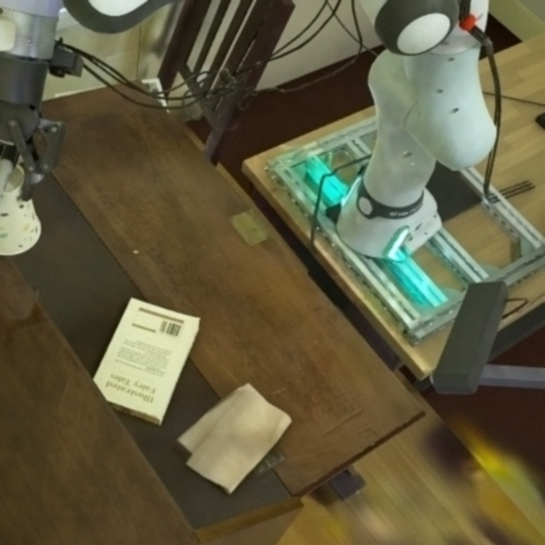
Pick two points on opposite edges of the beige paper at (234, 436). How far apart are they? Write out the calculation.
Physical size ≈ 11.9 cm
Endpoints: (207, 412), (260, 460)
Size in pixels = √((260 - 207)² + (460 - 412)²) = 72 px
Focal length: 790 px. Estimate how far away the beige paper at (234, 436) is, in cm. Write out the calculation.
Depth = focal length × physical size / size in pixels = 790 × 11.9 / 72 = 130.6 cm
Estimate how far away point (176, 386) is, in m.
1.322
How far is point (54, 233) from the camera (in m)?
1.447
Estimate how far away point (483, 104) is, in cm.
125.1
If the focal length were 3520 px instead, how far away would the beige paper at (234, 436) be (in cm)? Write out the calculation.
Depth = focal length × physical size / size in pixels = 3520 × 11.9 / 72 = 581.8 cm
